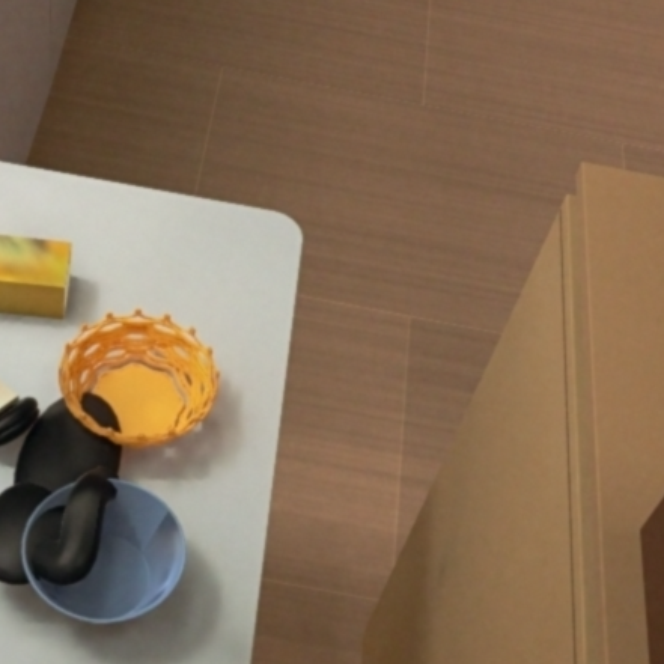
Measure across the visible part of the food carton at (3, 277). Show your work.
Real size ≈ 8.1 cm
Edge pixels: (0, 312), (8, 235)
Size in the image = √((8 - 0)² + (312 - 235)²) = 77 px
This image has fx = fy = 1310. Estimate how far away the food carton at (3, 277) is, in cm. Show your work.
Distance = focal length × real size / size in the image = 1310 × 8.1 / 77 = 137.8 cm
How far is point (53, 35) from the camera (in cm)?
258.5
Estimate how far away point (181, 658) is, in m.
1.146
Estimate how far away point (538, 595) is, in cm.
110.6
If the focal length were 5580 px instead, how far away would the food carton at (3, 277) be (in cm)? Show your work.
Distance = focal length × real size / size in the image = 5580 × 8.1 / 77 = 587.0 cm
